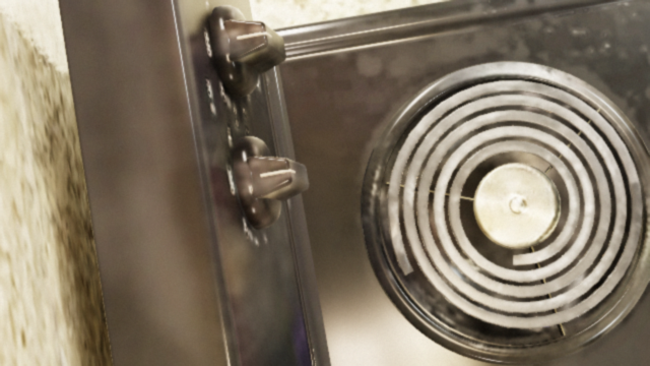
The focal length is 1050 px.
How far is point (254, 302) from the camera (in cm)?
53.2
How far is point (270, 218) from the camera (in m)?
0.555
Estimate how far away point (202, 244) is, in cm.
49.4
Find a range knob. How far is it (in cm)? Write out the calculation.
Location: (252, 56)
Edges: (217, 65), (261, 21)
Apparent size = √((261 − 217)² + (65 − 21)²) = 62 px
True size ≈ 3.3 cm
Depth = focal length × true size / apparent size = 1050 × 3.3 / 62 = 55.9 cm
